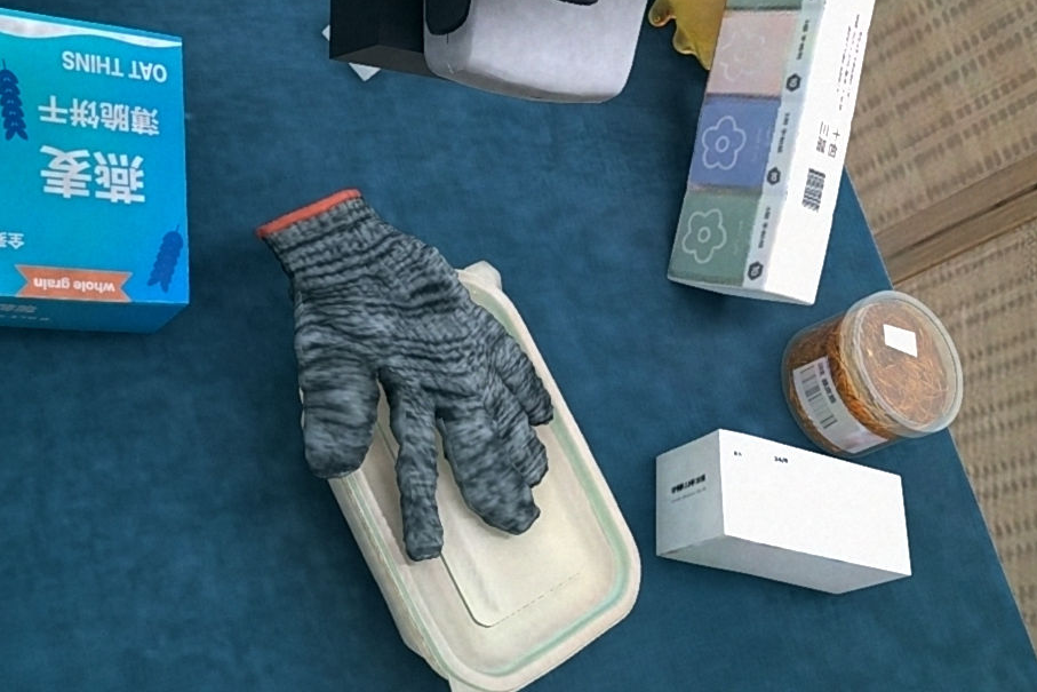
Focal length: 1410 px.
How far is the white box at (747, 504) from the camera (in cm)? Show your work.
Actual span: about 13.9 cm
Endpoints: (656, 485), (906, 538)
Span in the image = sqrt((906 - 656)^2 + (538 - 485)^2) = 256 px
Depth = focal length * actual span / span in the image = 1410 * 13.9 / 256 = 76.6 cm
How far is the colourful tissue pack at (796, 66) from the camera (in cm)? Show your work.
Actual span: about 8.5 cm
Endpoints: (714, 49), (858, 79)
Span in the image = sqrt((858 - 714)^2 + (79 - 49)^2) = 147 px
Depth = focal length * actual span / span in the image = 1410 * 8.5 / 147 = 81.5 cm
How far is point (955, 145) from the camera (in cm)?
149.0
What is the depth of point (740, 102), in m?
0.82
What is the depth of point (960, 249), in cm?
146.6
